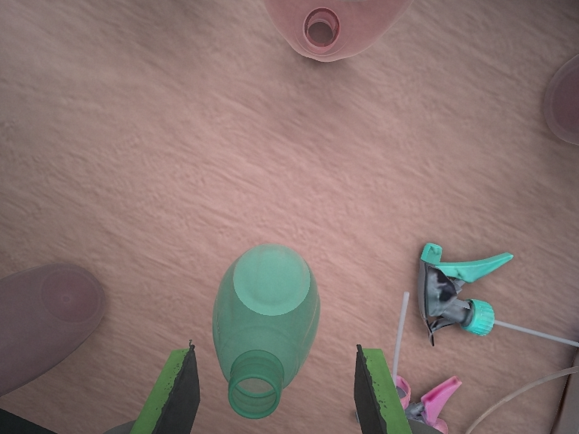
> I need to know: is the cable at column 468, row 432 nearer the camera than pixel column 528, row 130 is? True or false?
false
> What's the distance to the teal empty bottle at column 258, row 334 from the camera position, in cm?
approx. 16 centimeters
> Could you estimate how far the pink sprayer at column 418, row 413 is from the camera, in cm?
approx. 29 centimeters
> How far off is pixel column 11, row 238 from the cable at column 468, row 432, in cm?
approx. 49 centimeters
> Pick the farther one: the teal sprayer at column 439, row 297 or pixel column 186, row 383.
the teal sprayer at column 439, row 297
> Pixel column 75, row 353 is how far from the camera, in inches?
approx. 12 inches
